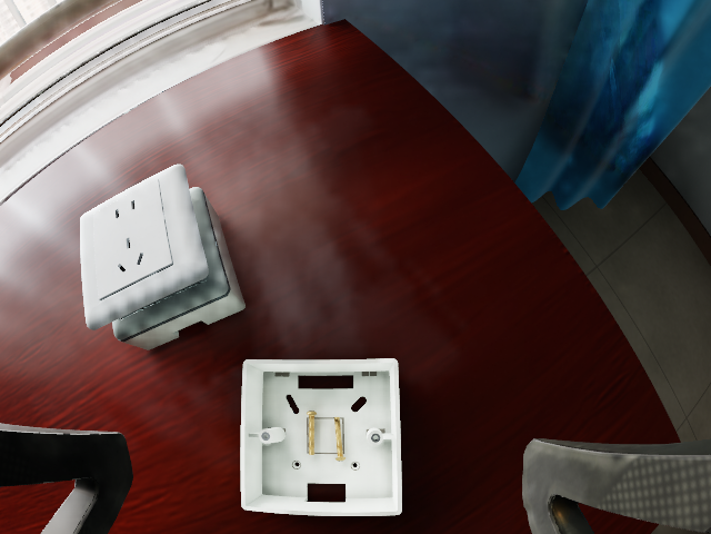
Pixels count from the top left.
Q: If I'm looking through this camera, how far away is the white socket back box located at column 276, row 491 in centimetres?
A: 19.9 cm
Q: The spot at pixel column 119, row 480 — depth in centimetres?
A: 6.3 cm
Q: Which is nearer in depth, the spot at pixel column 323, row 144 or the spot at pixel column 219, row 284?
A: the spot at pixel column 219, row 284
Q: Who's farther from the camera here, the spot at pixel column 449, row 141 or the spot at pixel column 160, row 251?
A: the spot at pixel column 449, row 141
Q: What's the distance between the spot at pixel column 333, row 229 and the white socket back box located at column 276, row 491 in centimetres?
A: 18.6 cm
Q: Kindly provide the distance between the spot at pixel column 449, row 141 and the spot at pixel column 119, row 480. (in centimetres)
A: 31.6 cm
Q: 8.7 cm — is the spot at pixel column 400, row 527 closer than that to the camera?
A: no
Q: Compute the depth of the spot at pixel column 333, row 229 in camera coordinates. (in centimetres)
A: 27.1 cm
